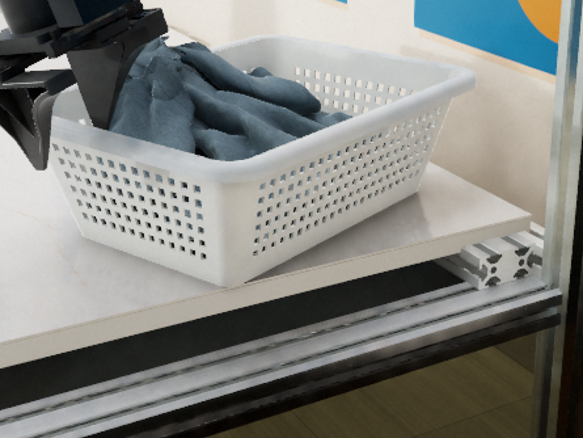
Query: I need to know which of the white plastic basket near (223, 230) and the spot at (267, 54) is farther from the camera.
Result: The spot at (267, 54) sits farther back.
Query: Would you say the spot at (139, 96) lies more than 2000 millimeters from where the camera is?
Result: Nope.
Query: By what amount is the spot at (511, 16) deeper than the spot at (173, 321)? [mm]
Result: About 120 millimeters further away.
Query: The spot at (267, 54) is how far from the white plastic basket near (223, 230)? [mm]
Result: Looks like 348 millimeters.
